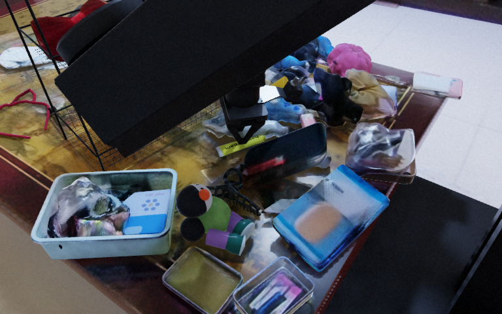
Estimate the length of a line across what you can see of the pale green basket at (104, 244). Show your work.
Real size ≈ 20.1 cm
Opposite edges: (37, 217), (174, 210)
Size in the image = √((174 - 37)² + (217 - 210)²) = 137 px
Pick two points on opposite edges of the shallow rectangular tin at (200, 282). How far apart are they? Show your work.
Real size ≈ 7.2 cm
Opposite edges: (186, 302), (218, 259)
Size in the image = √((218 - 186)² + (302 - 259)²) = 54 px
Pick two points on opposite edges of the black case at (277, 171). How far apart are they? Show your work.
Real size ≈ 14.8 cm
Opposite edges: (243, 185), (326, 153)
Size in the image = √((326 - 243)² + (185 - 153)²) = 89 px
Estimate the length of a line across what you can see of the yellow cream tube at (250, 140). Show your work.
Real size ≈ 10.8 cm
Opposite edges: (217, 152), (270, 134)
Size in the image = √((270 - 217)² + (152 - 134)²) = 56 px
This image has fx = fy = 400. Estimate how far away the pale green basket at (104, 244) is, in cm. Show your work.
Depth = focal length · real size / size in the image = 400 · 20.1 / 137 = 58.7 cm
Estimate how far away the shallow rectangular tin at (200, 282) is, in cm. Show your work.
Depth = focal length · real size / size in the image = 400 · 7.2 / 54 = 53.3 cm
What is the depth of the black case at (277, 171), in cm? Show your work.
Depth = focal length · real size / size in the image = 400 · 14.8 / 89 = 66.5 cm
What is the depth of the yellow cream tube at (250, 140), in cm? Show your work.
Depth = focal length · real size / size in the image = 400 · 10.8 / 56 = 77.1 cm
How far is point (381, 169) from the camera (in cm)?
66.1
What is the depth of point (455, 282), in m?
0.815
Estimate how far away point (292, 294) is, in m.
0.534
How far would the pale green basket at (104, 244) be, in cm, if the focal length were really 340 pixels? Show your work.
Depth = focal length · real size / size in the image = 340 · 20.1 / 137 = 49.9 cm
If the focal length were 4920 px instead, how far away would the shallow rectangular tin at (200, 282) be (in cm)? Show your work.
Depth = focal length · real size / size in the image = 4920 · 7.2 / 54 = 656.0 cm
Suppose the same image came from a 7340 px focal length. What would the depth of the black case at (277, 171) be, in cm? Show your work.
Depth = focal length · real size / size in the image = 7340 · 14.8 / 89 = 1220.6 cm
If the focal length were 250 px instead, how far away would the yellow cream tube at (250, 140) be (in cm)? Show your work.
Depth = focal length · real size / size in the image = 250 · 10.8 / 56 = 48.2 cm
